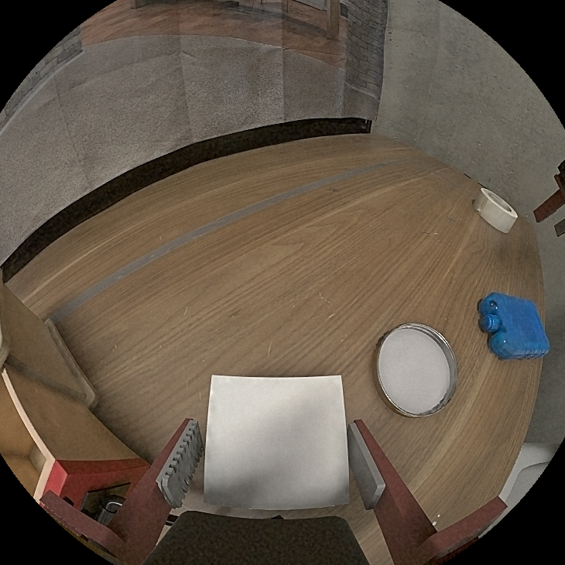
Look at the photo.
**Question:** How far into the scene is the round lid located at (405, 376), counting from the camera?
[1] 2.9 inches
[2] 6.3 inches
**Answer:** 2

**Question:** From the camera, how far is the white box located at (265, 457)?
[1] 2.0 inches
[2] 3.0 inches
**Answer:** 2

**Question:** What's the distance from my viewpoint to the wooden drawer box located at (44, 349)?
[1] 7.0 inches
[2] 2.8 inches
[3] 11.0 inches
[4] 4.5 inches
**Answer:** 4

